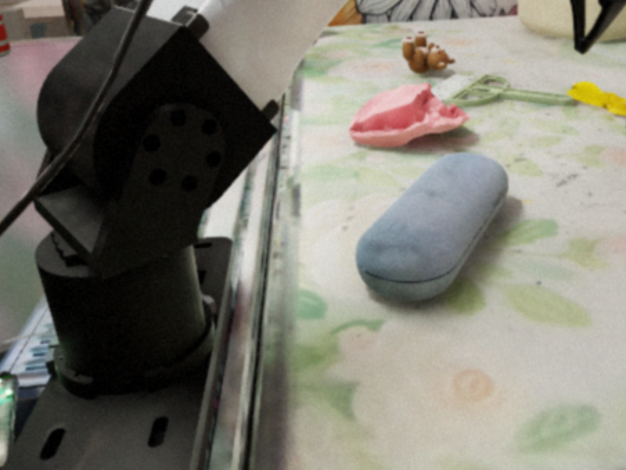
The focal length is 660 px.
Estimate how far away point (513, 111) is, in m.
0.68
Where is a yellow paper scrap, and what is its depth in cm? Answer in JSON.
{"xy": [582, 93], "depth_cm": 69.2}
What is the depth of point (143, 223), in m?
0.25
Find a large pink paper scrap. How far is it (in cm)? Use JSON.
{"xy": [421, 115], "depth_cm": 60.6}
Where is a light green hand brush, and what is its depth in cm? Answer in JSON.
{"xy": [457, 86], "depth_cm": 75.4}
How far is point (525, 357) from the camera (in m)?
0.33
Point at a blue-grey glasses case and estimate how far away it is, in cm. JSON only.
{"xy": [428, 226], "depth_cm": 38.4}
